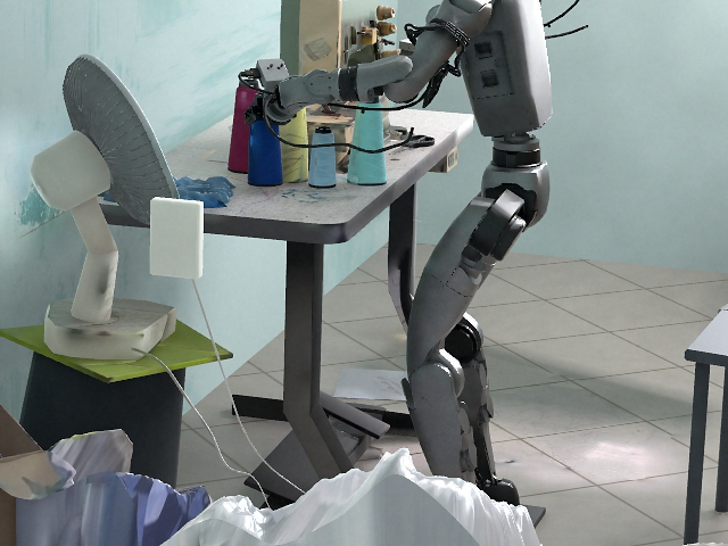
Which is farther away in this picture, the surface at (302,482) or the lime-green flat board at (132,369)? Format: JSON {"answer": "surface at (302,482)"}
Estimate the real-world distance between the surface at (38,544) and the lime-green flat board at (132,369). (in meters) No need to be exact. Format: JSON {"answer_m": 0.4}
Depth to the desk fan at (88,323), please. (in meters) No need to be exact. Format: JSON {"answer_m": 4.1}
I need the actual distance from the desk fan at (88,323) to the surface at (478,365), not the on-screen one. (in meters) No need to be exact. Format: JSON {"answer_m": 1.0}
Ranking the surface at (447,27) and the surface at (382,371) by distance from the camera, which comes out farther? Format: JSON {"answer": "surface at (382,371)"}
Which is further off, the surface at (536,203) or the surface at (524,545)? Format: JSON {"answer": "surface at (536,203)"}
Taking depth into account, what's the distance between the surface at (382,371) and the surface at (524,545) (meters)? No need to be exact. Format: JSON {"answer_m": 2.0}
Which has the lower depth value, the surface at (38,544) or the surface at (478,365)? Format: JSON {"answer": "surface at (38,544)"}
